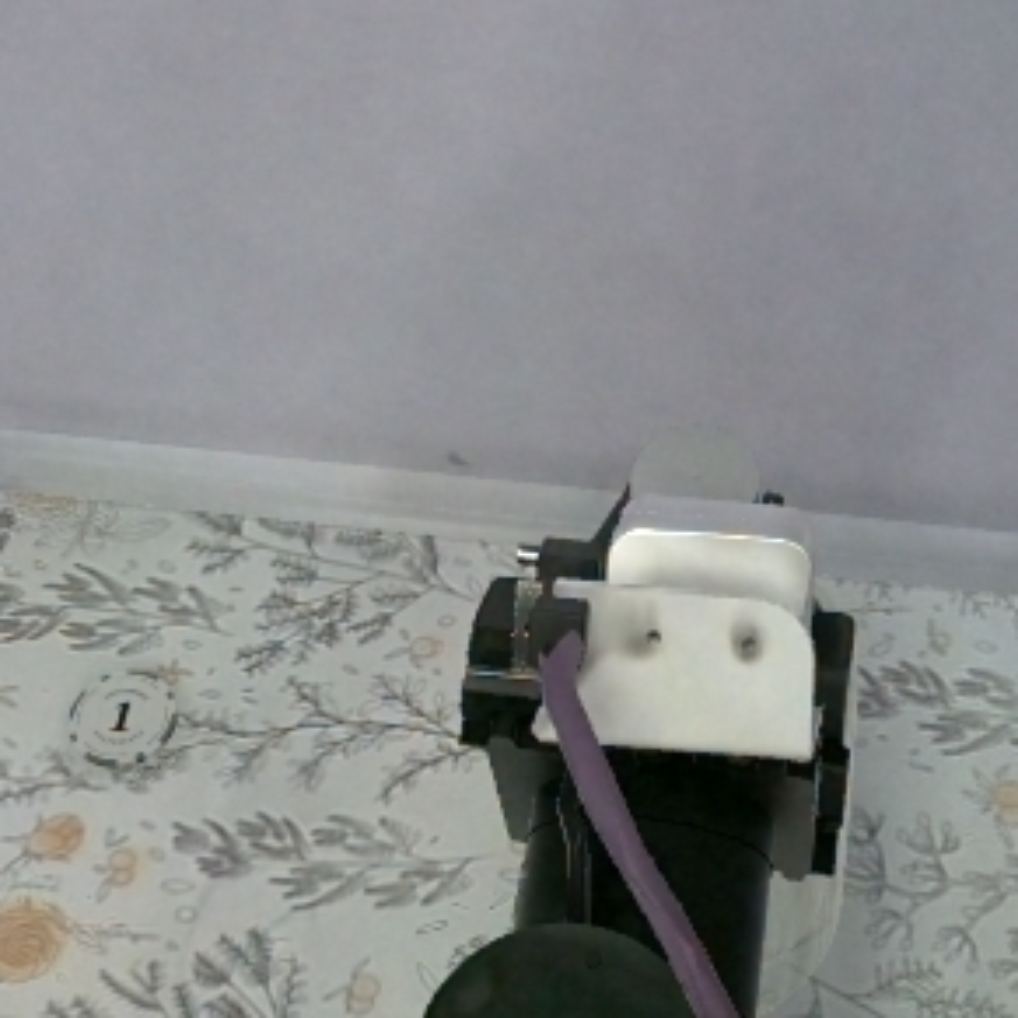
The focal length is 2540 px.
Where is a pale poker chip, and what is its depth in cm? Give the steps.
Location: (134, 704)
Endpoints: (84, 758), (164, 678)
Size in the image = √((164 - 84)² + (758 - 678)²) = 113 px
Physical size ≈ 4.0 cm
Distance from the camera = focal length × physical size / size in the image = 2540 × 4.0 / 113 = 89.9 cm
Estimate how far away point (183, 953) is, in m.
0.87
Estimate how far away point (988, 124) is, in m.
0.83
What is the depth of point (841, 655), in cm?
56.3
